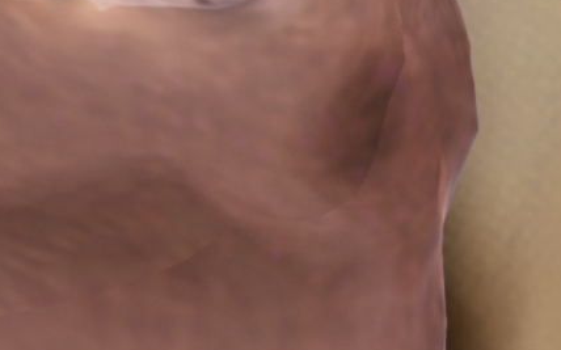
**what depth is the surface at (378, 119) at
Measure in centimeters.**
48.9 centimetres

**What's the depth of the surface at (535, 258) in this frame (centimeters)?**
54.3 centimetres

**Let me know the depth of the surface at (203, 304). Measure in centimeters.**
50.5 centimetres

